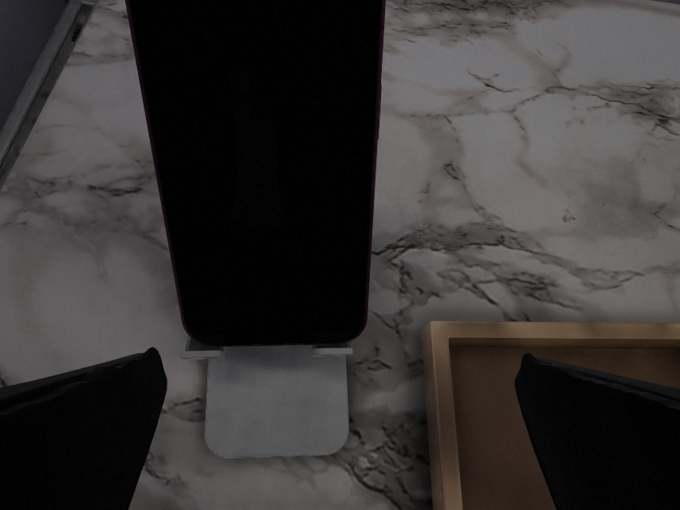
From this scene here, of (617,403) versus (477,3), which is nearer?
(617,403)

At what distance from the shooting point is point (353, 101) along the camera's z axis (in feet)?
0.526

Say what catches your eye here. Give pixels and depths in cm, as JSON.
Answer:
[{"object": "phone stand", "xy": [312, 393], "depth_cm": 25.3}, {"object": "black phone", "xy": [241, 143], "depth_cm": 16.5}]

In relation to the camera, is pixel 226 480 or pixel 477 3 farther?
pixel 477 3

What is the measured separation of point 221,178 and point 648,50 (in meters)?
0.321

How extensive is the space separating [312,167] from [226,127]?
29 mm

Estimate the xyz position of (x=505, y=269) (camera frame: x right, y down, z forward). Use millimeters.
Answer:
(89, 8, 291)

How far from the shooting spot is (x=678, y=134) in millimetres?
329

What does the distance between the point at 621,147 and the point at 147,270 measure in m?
0.285

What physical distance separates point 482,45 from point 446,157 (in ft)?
0.301

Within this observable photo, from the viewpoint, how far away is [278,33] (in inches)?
5.86

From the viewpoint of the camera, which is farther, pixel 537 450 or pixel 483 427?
pixel 483 427

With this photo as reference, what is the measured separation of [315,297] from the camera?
0.198m

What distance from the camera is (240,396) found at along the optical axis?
25.2 centimetres

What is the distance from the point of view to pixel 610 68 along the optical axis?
1.138 feet

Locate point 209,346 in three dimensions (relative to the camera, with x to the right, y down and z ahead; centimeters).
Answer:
(-5.2, 3.6, 21.1)

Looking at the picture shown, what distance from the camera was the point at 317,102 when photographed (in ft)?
0.524

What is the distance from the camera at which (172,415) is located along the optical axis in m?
0.255
